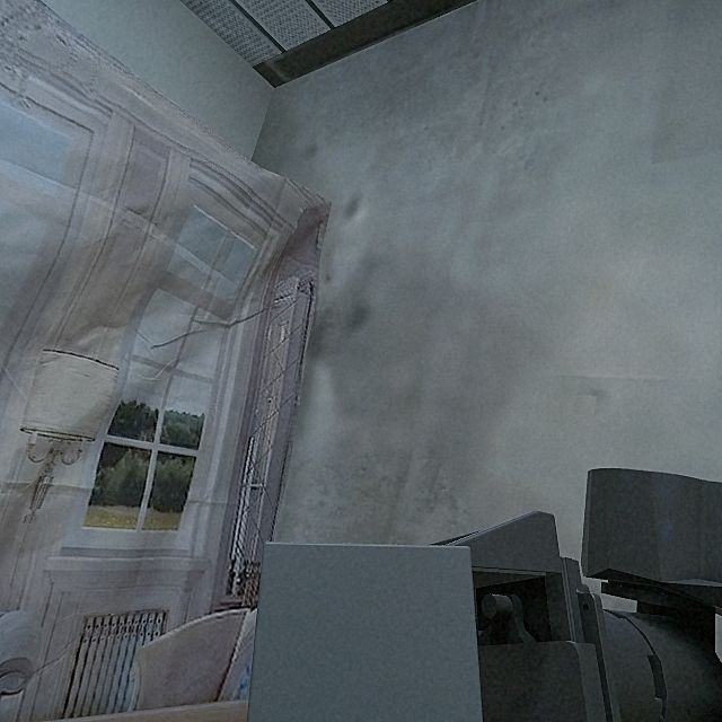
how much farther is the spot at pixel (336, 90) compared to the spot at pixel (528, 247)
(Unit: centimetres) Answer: 59.6
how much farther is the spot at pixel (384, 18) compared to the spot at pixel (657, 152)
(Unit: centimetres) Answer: 55.7
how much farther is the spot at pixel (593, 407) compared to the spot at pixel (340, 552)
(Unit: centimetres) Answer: 77.6
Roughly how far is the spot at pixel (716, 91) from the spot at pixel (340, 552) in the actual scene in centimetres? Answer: 113.2
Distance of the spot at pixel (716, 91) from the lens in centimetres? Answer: 97.6
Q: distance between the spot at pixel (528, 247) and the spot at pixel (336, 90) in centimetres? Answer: 90.6
